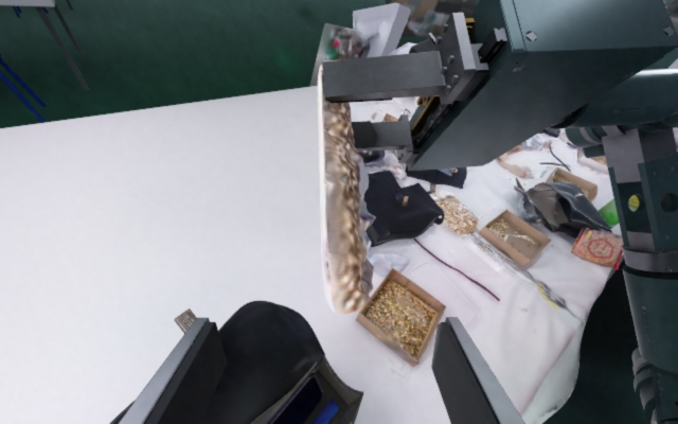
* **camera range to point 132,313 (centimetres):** 50.9
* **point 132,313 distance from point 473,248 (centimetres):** 86.6
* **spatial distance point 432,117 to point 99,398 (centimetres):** 65.0
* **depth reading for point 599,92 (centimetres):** 14.7
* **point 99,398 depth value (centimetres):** 41.5
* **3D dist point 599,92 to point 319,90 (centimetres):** 16.7
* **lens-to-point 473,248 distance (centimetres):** 74.4
